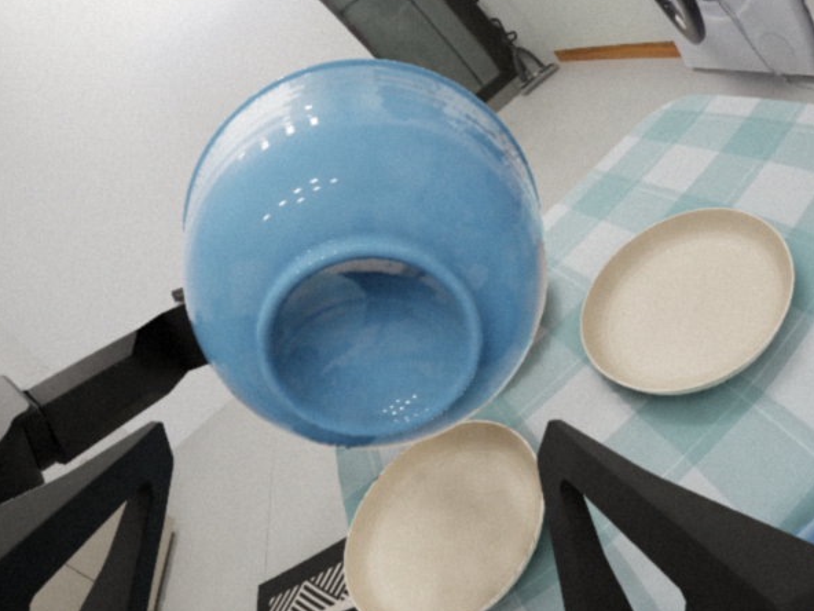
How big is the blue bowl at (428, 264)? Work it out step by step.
True size ≈ 12.2 cm
Edge pixels: (181, 253), (547, 253)
Apparent size = 547 - 181 = 366 px
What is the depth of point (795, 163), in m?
0.32
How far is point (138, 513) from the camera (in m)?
0.09
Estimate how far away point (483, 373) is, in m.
0.15
